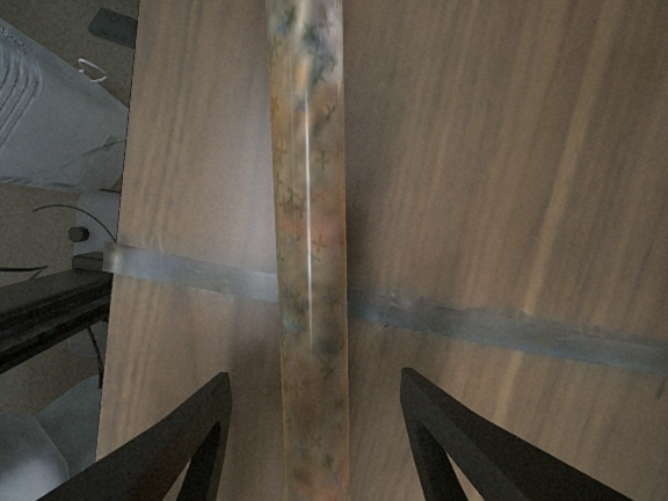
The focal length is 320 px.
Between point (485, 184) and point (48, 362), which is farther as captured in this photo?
point (48, 362)

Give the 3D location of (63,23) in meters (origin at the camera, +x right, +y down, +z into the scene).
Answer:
(-0.820, -0.685, 0.885)

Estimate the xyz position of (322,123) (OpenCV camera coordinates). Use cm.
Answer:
(-0.5, -5.1, 12.8)

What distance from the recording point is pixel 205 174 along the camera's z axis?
0.155 metres

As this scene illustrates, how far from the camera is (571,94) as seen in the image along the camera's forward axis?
168 millimetres

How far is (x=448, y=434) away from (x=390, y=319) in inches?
3.82

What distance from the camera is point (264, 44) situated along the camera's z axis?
15.1 cm

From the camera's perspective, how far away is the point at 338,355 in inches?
5.65

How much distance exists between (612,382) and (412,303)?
0.119 meters

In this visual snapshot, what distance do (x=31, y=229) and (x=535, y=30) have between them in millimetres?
1338

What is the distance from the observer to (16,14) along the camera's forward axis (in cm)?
86.8

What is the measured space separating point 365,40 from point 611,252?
6.48 inches

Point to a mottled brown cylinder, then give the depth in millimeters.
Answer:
(306, 116), 126 millimeters

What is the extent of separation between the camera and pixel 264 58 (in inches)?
5.97

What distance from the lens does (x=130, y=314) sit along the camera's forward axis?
0.526ft

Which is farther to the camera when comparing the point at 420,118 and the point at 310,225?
the point at 420,118

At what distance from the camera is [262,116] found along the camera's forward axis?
0.508 feet

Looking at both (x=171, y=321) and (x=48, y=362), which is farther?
(x=48, y=362)
